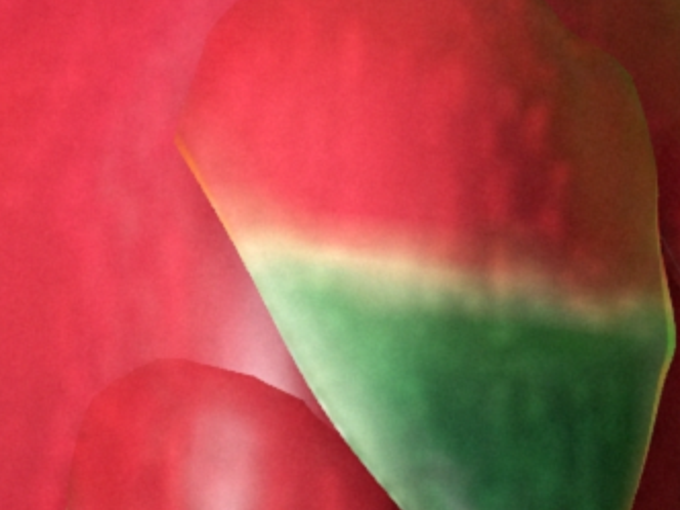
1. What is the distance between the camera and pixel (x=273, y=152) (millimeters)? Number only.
94
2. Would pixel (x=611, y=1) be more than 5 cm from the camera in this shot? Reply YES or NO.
YES.
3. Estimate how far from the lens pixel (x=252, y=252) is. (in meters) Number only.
0.092
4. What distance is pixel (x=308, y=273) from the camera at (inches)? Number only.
3.6
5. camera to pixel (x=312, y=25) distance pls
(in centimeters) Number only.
9.6
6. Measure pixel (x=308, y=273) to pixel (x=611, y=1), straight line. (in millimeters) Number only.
33
